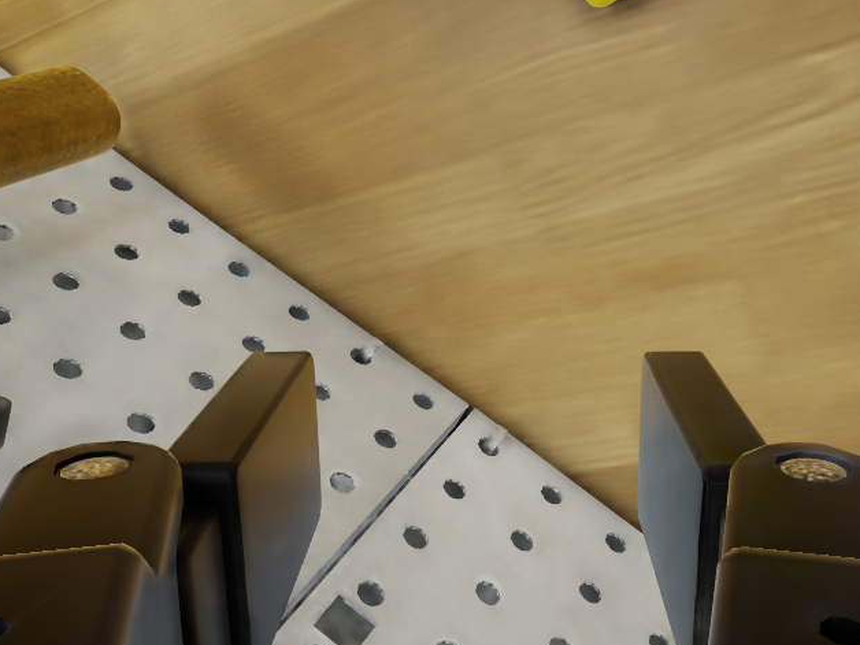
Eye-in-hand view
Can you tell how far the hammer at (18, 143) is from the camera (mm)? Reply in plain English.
Looks like 260 mm.

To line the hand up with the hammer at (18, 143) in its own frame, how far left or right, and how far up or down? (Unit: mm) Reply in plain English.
Move the gripper 123 mm left and 22 mm up.

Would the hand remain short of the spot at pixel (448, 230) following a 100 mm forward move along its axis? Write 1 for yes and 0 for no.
1

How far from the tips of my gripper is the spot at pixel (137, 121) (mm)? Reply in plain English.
Around 269 mm, I'd say.

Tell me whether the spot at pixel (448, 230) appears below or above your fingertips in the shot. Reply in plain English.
In the shot, the spot at pixel (448, 230) is above the fingertips.

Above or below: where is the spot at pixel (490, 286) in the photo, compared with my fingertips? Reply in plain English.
In the photo, the spot at pixel (490, 286) is above the fingertips.

